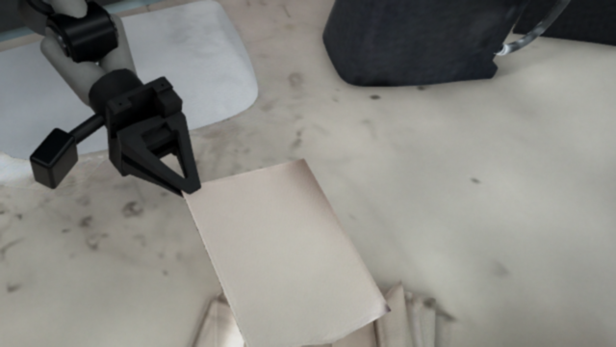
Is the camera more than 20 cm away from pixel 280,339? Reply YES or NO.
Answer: YES
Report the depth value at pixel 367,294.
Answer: 58.4 cm
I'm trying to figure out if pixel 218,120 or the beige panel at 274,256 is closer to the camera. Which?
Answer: the beige panel at 274,256
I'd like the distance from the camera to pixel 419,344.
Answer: 63.0 cm
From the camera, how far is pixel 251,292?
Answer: 56.1 cm
